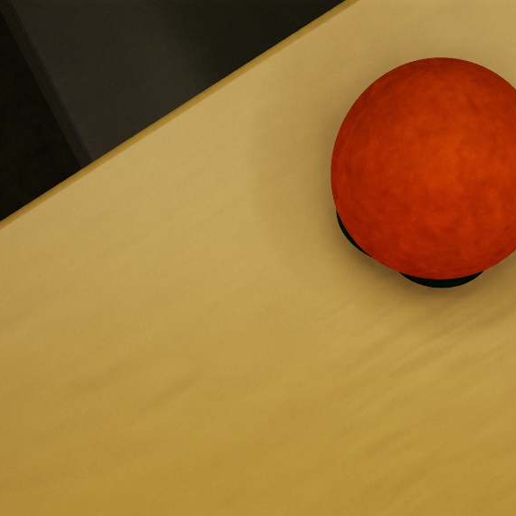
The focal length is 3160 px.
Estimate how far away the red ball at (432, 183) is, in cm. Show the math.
Actual size ≈ 4.8 cm
Edge pixels: (385, 265), (496, 73)
Size in pixels = √((496 - 385)² + (265 - 73)²) = 222 px
Depth = focal length · actual size / size in pixels = 3160 · 4.8 / 222 = 68.3 cm
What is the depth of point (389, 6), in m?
0.719
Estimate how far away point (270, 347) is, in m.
0.693
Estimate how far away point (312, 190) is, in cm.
70.5
